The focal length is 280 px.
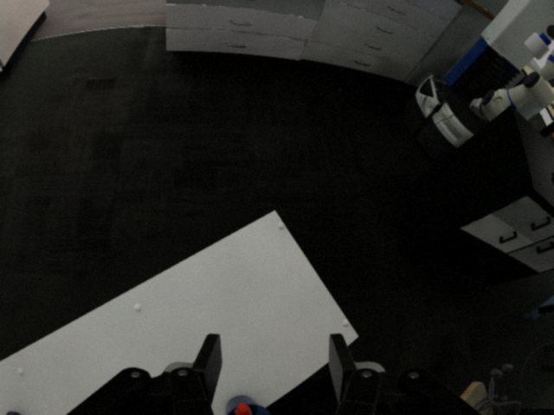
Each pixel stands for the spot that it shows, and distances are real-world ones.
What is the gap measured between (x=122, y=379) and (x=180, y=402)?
0.100ft

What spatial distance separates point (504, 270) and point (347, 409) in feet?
5.900

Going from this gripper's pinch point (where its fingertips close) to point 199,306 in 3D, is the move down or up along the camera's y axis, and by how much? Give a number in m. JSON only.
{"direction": "down", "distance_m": 0.090}

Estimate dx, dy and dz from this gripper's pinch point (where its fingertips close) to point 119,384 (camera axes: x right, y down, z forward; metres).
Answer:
(-0.057, -0.012, -0.064)

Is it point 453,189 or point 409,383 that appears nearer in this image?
point 409,383

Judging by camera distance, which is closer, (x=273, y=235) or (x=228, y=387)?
(x=228, y=387)

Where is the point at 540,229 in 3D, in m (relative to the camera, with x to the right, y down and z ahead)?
(0.994, 0.083, 0.730)

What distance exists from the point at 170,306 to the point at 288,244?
24.3 centimetres

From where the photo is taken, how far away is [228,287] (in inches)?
18.46

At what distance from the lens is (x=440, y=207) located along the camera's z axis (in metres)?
1.075

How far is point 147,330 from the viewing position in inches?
15.97

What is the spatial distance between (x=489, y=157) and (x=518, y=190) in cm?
22.7

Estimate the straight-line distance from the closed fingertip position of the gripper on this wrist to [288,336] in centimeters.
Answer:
35.3

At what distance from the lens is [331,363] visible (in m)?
0.127

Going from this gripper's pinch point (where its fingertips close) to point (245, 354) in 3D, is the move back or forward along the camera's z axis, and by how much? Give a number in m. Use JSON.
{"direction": "forward", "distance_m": 0.290}

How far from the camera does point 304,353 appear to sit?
0.455m

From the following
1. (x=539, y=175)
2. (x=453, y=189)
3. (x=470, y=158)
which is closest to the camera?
(x=539, y=175)

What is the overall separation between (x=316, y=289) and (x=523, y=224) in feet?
2.848

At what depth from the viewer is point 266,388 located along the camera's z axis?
41.5 cm

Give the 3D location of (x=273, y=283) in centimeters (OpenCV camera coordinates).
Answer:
(-0.7, 13.5, 49.1)

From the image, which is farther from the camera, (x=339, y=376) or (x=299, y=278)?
(x=299, y=278)

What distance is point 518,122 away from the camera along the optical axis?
72.7 cm

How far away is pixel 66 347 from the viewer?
0.350m

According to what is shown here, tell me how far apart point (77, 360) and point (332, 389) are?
0.907 metres

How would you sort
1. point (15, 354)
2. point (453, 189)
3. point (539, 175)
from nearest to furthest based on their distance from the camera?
point (15, 354) < point (539, 175) < point (453, 189)

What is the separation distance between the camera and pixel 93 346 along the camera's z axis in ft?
1.206

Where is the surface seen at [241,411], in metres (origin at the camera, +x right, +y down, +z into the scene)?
(-0.044, 0.259, 0.290)
